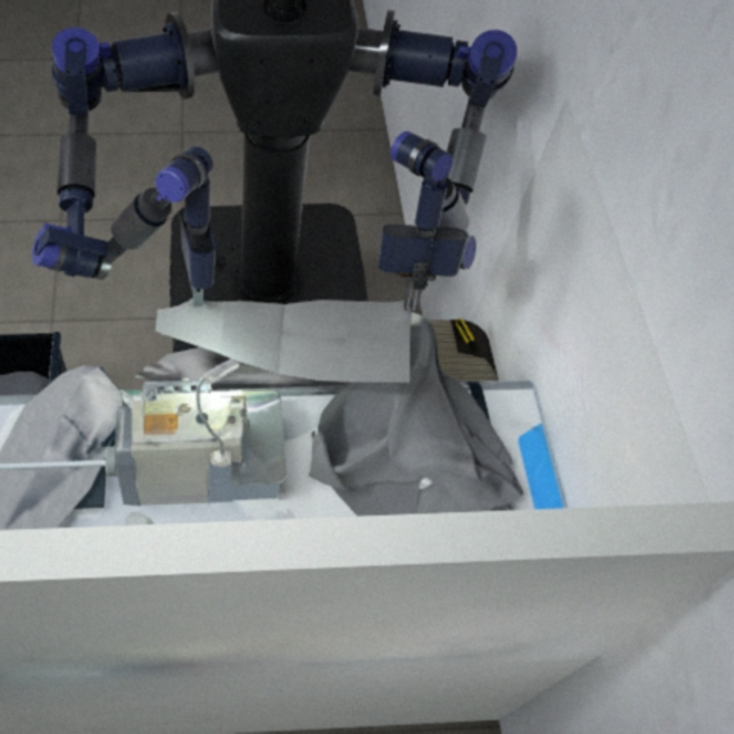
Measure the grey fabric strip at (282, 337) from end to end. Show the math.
Physical size ~ 50.2 cm
Edges: (166, 335), (409, 341)
Apparent size = sqrt((409 - 166)**2 + (341 - 335)**2) = 243 px
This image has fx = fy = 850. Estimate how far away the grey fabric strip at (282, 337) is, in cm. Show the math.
Distance = focal length * physical size / apparent size = 850 * 50.2 / 243 = 175.6 cm
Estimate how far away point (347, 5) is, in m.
1.758
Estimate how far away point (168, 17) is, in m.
1.799
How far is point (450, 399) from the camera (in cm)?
188.2
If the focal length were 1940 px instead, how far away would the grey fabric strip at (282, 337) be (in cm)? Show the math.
Distance = focal length * physical size / apparent size = 1940 * 50.2 / 243 = 400.8 cm
